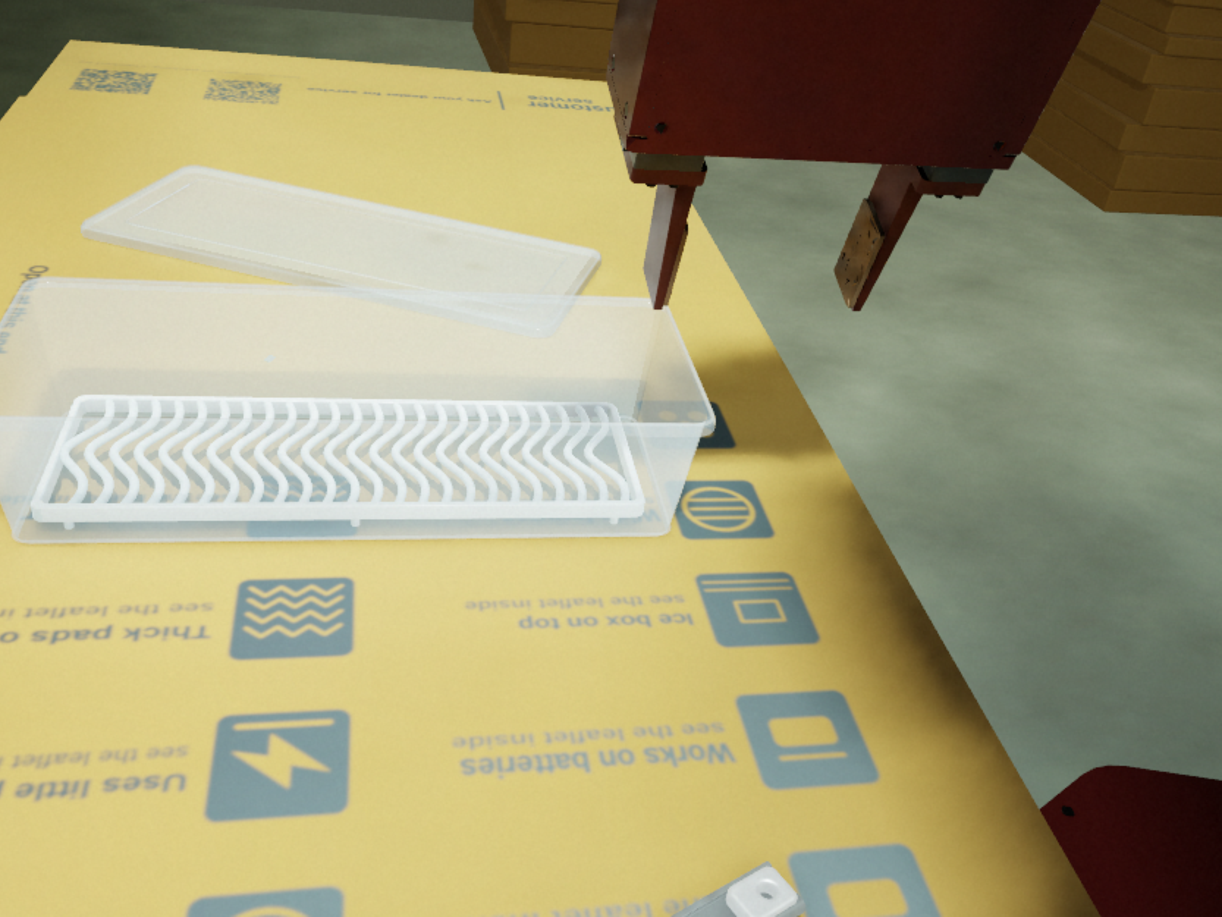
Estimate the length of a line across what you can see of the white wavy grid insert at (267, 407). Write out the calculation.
Actual size ≈ 24.7 cm
Edges: (72, 405), (617, 412)
Apparent size = √((617 - 72)² + (412 - 405)²) = 545 px
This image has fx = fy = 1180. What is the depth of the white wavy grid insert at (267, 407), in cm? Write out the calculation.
Distance = focal length · actual size / apparent size = 1180 · 24.7 / 545 = 53.5 cm
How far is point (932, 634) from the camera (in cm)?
48.6
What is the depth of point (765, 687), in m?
0.447
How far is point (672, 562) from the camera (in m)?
0.503
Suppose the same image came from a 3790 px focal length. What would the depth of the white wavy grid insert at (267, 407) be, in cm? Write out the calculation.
Distance = focal length · actual size / apparent size = 3790 · 24.7 / 545 = 171.8 cm
